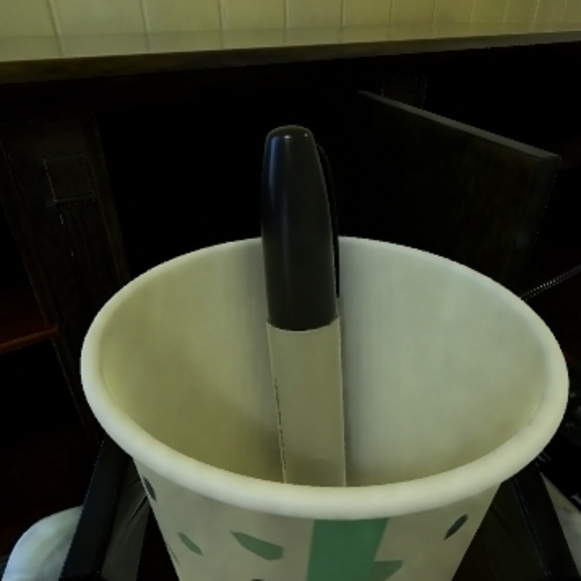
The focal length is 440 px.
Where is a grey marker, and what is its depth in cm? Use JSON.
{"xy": [317, 377], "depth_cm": 11.7}
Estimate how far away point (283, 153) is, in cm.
10.2
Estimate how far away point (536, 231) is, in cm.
15.4
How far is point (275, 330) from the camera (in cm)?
11.6
